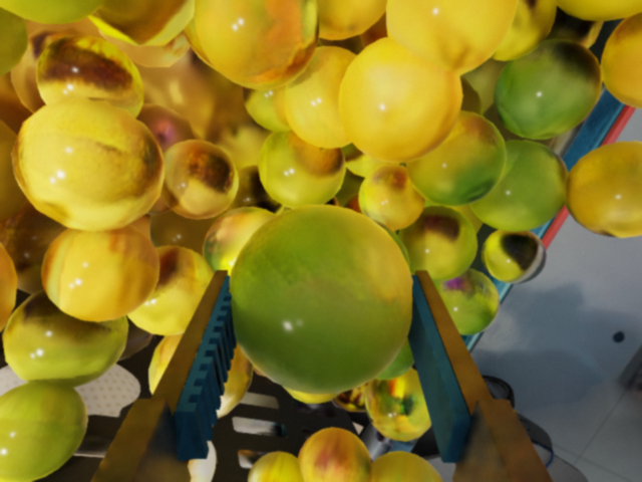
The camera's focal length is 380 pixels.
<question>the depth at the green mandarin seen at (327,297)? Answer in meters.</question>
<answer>It's roughly 0.091 m from the lens.</answer>
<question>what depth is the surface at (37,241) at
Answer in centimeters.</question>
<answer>About 17.6 cm.</answer>
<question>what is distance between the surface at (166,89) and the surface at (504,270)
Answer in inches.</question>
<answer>My estimate is 9.4 in.</answer>
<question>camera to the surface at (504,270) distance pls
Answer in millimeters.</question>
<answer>Approximately 242 mm.</answer>
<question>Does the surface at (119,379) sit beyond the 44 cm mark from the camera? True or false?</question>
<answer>false</answer>
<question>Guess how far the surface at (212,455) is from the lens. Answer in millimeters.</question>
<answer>Close to 191 mm.</answer>
